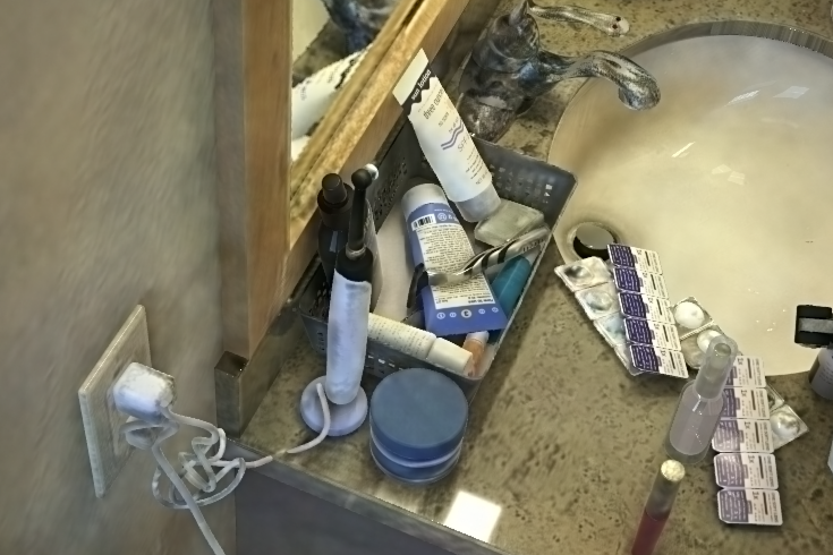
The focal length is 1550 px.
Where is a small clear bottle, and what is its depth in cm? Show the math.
Location: (695, 425)
Endpoints: (672, 415), (714, 432)
Size in the image = √((714 − 672)² + (432 − 415)²) = 45 px
Physical size ≈ 3.3 cm
Distance = focal length × physical size ÷ size in the image = 1550 × 3.3 ÷ 45 = 113.7 cm
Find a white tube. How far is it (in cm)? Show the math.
Location: (451, 143)
Endpoints: (406, 70), (486, 218)
Size in the image = √((486 − 406)² + (218 − 70)²) = 168 px
Physical size ≈ 14.3 cm
Distance = focal length × physical size ÷ size in the image = 1550 × 14.3 ÷ 168 = 131.9 cm
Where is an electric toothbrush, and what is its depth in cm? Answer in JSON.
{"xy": [345, 380], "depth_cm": 114.1}
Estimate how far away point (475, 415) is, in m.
1.186
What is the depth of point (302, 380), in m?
1.196
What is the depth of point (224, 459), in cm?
121.9
